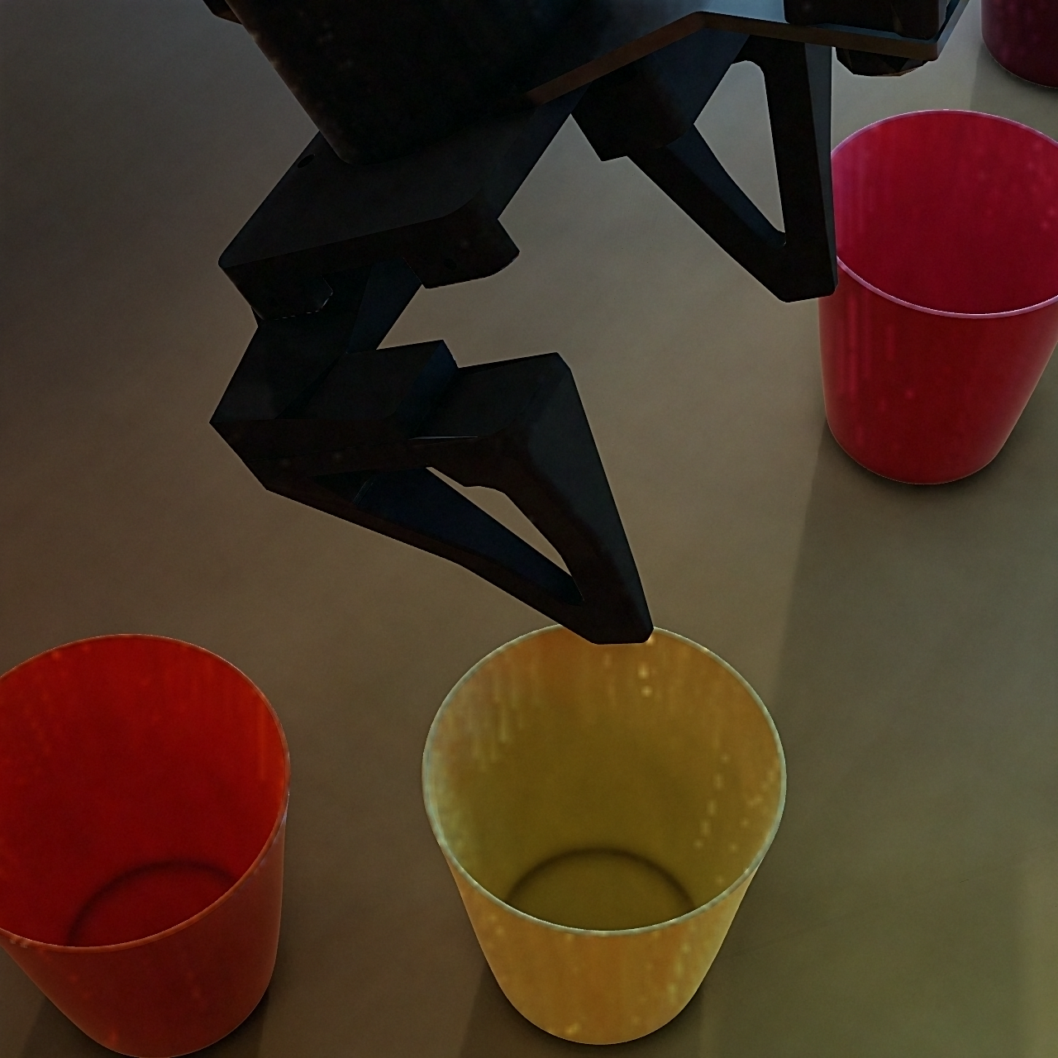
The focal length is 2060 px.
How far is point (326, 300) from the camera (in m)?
0.367
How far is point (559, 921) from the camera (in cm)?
49.8
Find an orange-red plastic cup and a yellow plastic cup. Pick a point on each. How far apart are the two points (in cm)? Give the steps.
Orange-red plastic cup: at (155, 769), depth ≈ 48.4 cm
Yellow plastic cup: at (657, 798), depth ≈ 49.0 cm
Gap across the image ≈ 11.9 cm
Depth gap = 49.0 - 48.4 = 0.6 cm
Distance = sqrt(gap across the image^2 + depth gap^2) = sqrt(11.9^2 + 0.6^2) = 11.9 cm
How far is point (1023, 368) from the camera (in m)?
0.535
